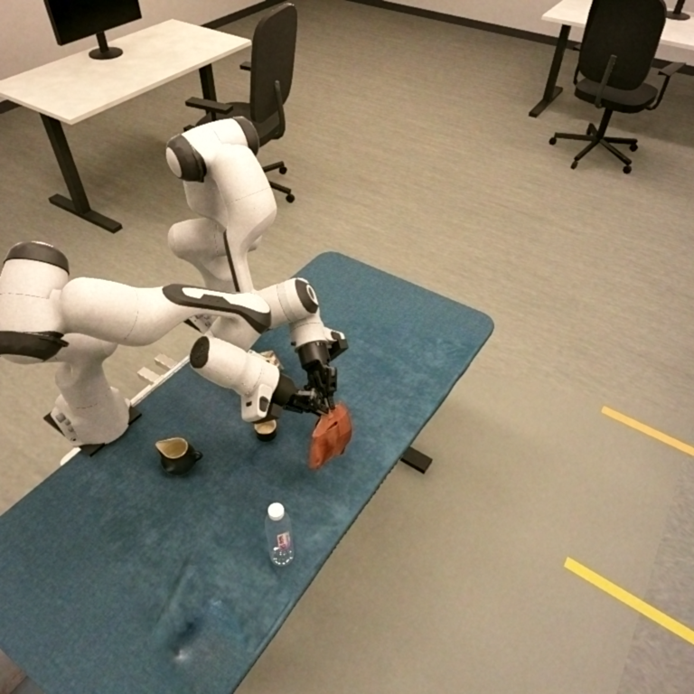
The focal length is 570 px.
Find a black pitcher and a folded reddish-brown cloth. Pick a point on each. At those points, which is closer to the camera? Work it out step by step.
Black pitcher: at (181, 453), depth ≈ 150.6 cm
Folded reddish-brown cloth: at (328, 444), depth ≈ 134.3 cm
Depths: 134.3 < 150.6
Closer to the camera: folded reddish-brown cloth
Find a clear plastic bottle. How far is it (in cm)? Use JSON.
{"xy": [283, 532], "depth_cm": 119.1}
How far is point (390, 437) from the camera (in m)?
1.556
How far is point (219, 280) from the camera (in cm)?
165.1
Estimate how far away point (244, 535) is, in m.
1.356
